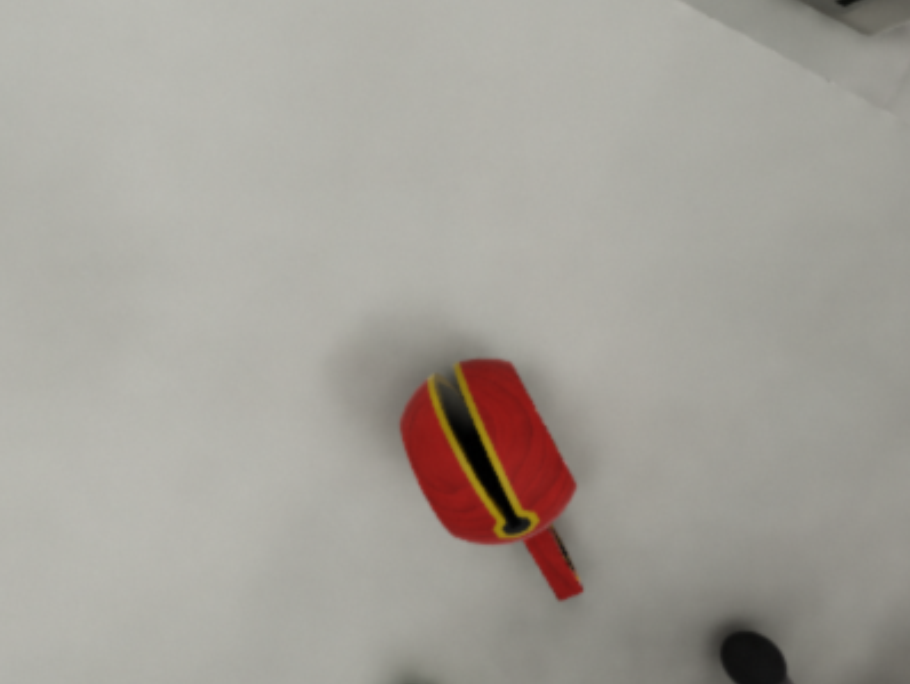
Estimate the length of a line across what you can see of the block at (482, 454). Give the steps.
Actual size: about 8.0 cm
Edges: (438, 372), (560, 601)
Size in pixels = sqrt((560 - 438)^2 + (601 - 372)^2) = 259 px
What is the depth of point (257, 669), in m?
0.203
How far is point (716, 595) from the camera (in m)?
0.197
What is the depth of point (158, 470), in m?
0.187
